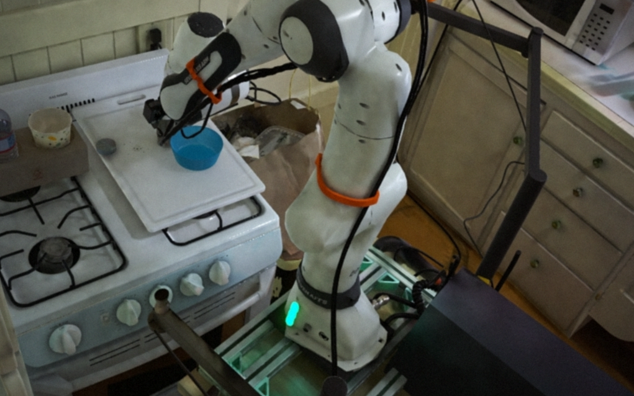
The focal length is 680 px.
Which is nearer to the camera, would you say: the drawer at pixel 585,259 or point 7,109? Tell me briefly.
The nearer one is point 7,109.
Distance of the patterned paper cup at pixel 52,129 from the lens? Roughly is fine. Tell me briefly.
Close to 1.5 m.
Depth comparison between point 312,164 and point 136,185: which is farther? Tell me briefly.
The more distant is point 312,164.
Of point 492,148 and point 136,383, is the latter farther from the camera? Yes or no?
no
